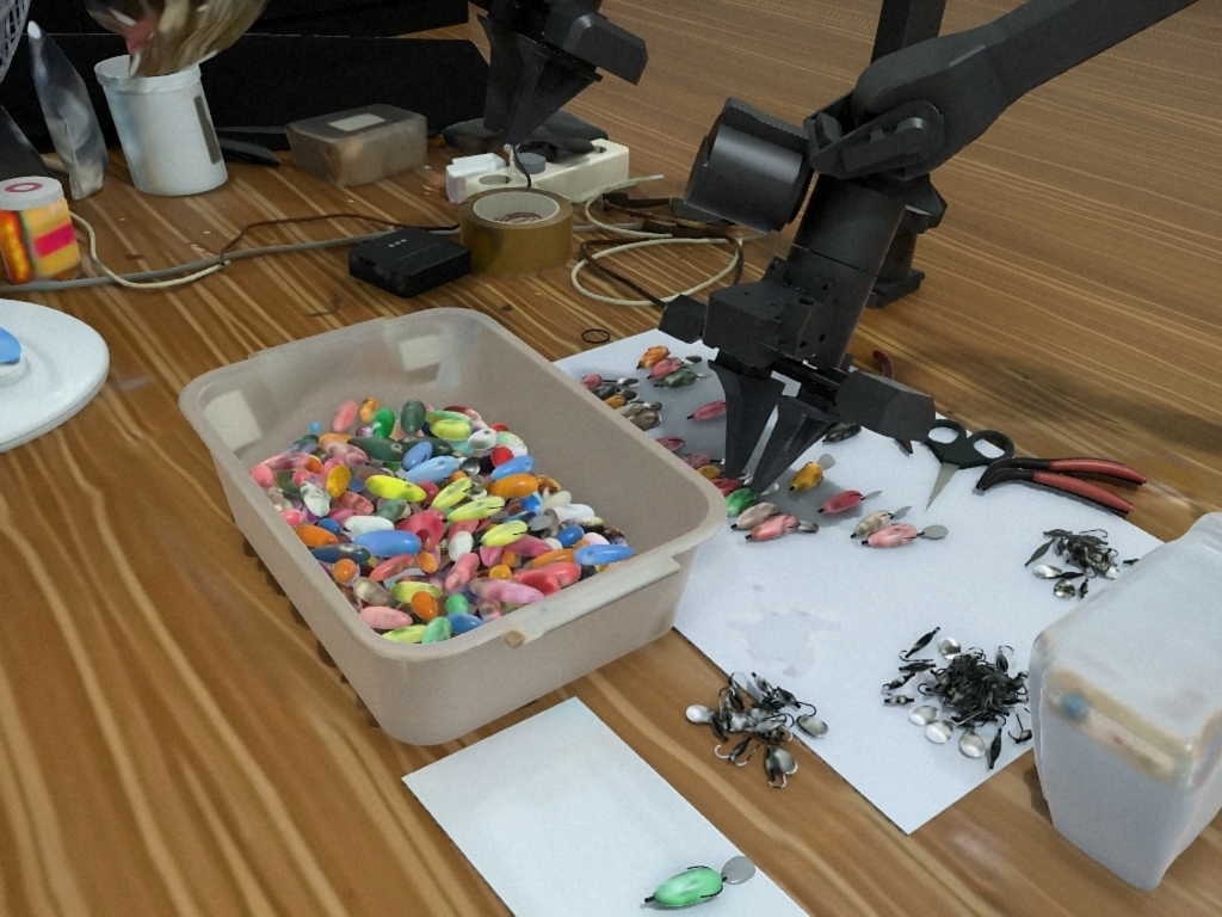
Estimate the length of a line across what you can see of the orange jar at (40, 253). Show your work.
Physical span ≈ 6.6 cm
Opposite edges: (31, 209), (46, 282)
Span in the image = √((46 − 31)² + (282 − 209)²) = 75 px
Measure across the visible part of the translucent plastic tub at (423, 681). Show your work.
Physical span ≈ 21.9 cm
Opposite edges: (278, 582), (618, 412)
Span in the image = √((618 − 278)² + (582 − 412)²) = 380 px
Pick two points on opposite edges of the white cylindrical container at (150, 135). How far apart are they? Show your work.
Physical span ≈ 9.5 cm
Opposite edges: (118, 135), (209, 111)
Span in the image = √((209 − 118)² + (135 − 111)²) = 94 px
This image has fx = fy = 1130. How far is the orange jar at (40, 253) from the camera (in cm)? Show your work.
Distance = focal length × physical span / span in the image = 1130 × 6.6 / 75 = 99.4 cm
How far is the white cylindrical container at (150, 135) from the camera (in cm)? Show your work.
Distance = focal length × physical span / span in the image = 1130 × 9.5 / 94 = 114.2 cm
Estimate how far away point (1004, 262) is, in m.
1.110
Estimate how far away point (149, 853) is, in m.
0.519
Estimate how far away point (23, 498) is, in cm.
74.1
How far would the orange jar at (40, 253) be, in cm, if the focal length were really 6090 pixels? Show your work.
Distance = focal length × physical span / span in the image = 6090 × 6.6 / 75 = 535.9 cm
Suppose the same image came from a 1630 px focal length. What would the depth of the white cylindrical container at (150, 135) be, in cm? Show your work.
Distance = focal length × physical span / span in the image = 1630 × 9.5 / 94 = 164.7 cm
